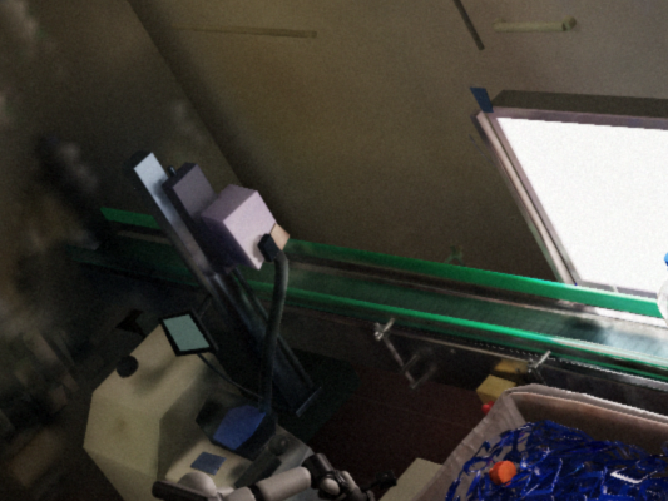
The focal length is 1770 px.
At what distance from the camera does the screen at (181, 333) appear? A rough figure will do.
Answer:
446 cm.
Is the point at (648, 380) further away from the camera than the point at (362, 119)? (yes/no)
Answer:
No.
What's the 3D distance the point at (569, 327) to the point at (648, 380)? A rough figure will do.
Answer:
35 cm.
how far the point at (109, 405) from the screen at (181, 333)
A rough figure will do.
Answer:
87 cm.
